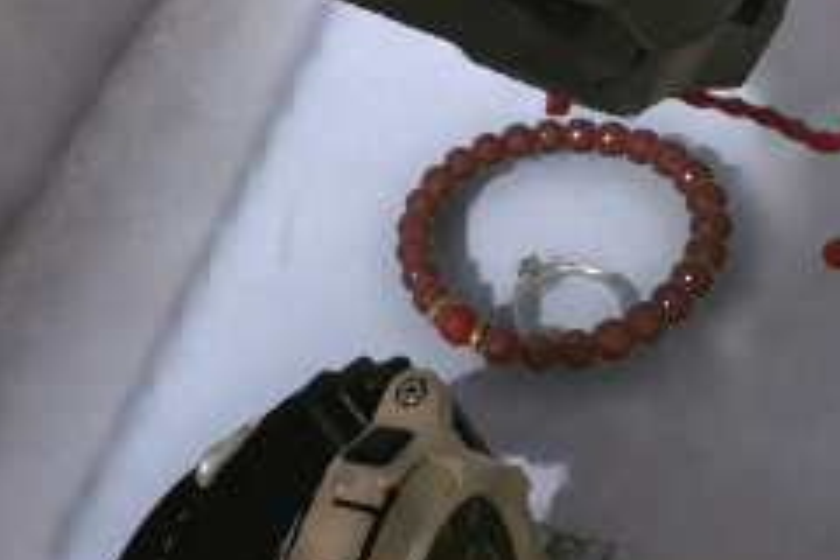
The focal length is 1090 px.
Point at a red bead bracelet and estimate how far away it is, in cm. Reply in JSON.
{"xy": [435, 295], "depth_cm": 20.0}
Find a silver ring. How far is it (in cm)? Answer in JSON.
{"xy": [537, 267], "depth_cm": 20.5}
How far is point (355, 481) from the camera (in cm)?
13.0
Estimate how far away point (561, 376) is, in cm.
19.4
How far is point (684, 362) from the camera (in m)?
0.189
